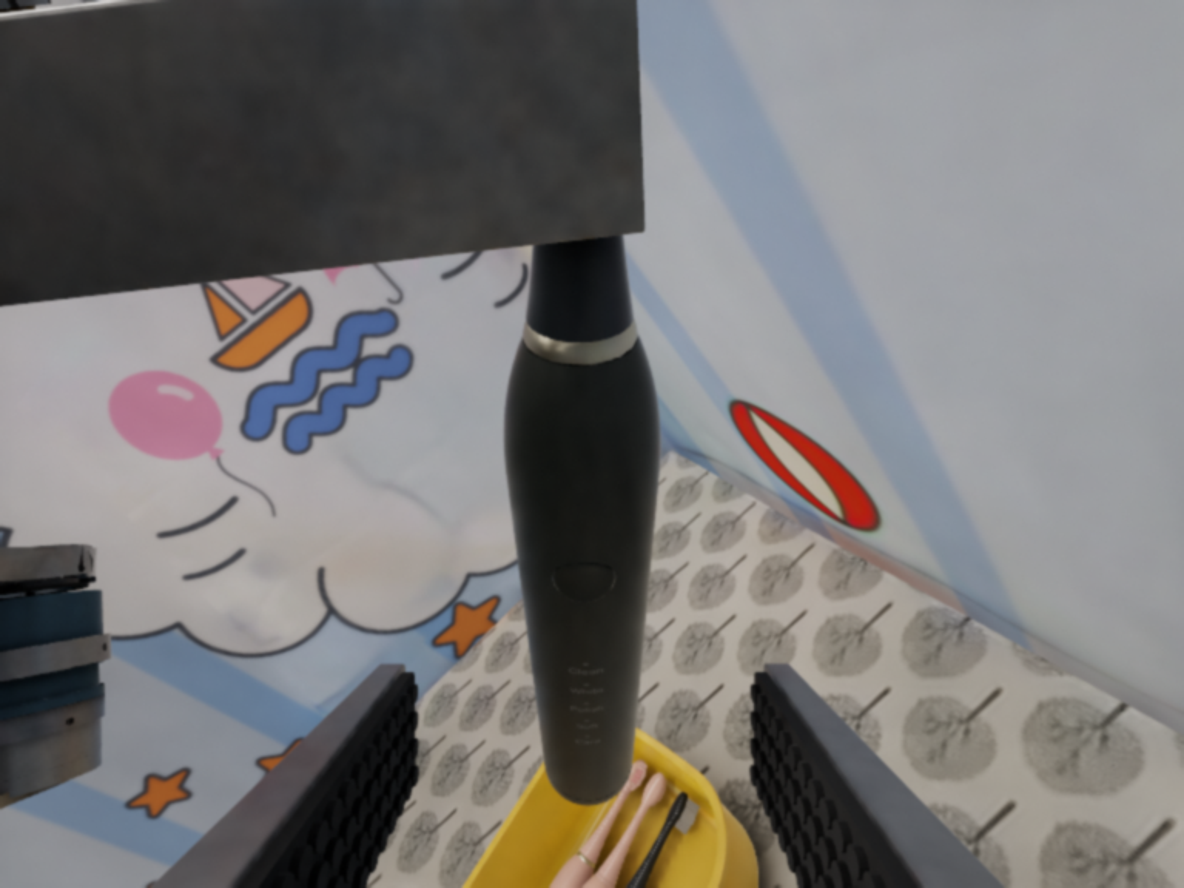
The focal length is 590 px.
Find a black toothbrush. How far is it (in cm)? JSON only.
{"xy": [575, 524], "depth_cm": 8.5}
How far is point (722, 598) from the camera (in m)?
0.534
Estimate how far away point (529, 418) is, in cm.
7.8
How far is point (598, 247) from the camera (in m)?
0.066
